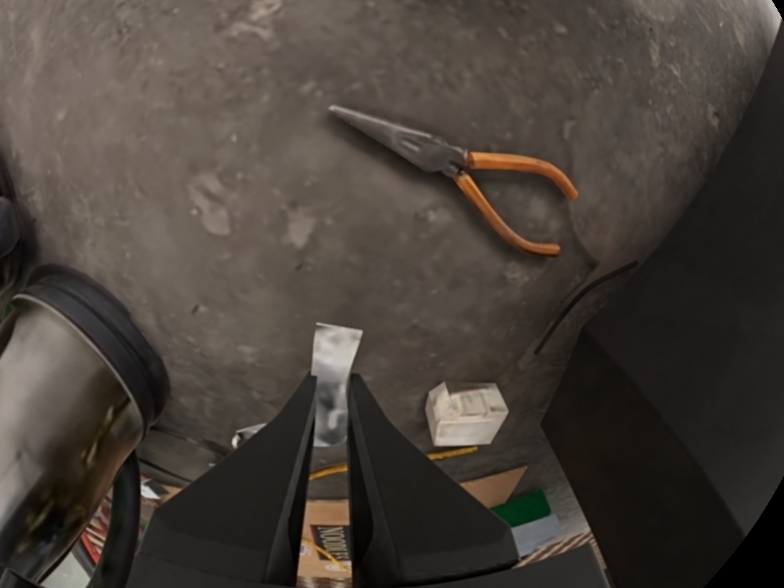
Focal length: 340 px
tool-frame planar end effector move to the pale grey rectangular packet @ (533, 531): Right by 8.8 inches, down by 12.8 inches
fingertips to the green block @ (527, 504): 15.8 inches
tool tip to the orange-handled needle-nose pliers @ (393, 133) along axis: 3.2 inches
the orange-handled needle-nose pliers @ (393, 133) side-to-side offset from the gripper axis: Right by 1.1 inches
remaining stroke from the jaw tips to the pale grey rectangular packet: 1.1 inches
wrist-cam fingertip alignment to the white adapter block @ (470, 406): Right by 3.5 inches, down by 3.7 inches
the orange-handled needle-nose pliers @ (393, 133) offset above or below gripper aim (wrist camera): Up by 3.0 inches
